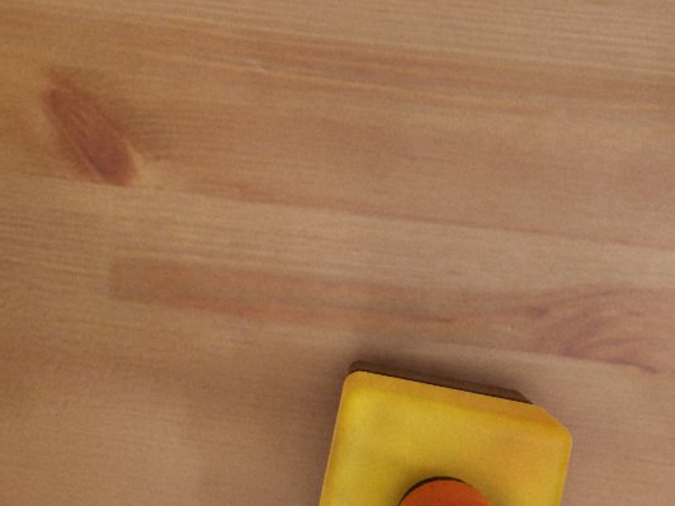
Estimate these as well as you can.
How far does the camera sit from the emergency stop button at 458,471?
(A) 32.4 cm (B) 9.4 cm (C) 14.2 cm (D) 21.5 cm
D
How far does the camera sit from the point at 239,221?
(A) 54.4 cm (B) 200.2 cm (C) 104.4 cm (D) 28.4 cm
D
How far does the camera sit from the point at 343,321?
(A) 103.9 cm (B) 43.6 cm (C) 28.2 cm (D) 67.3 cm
C
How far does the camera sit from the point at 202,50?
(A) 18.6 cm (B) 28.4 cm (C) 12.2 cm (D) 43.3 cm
B
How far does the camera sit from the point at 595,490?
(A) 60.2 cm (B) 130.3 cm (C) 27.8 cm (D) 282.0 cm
C
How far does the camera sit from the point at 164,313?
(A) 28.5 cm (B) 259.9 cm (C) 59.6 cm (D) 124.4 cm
A
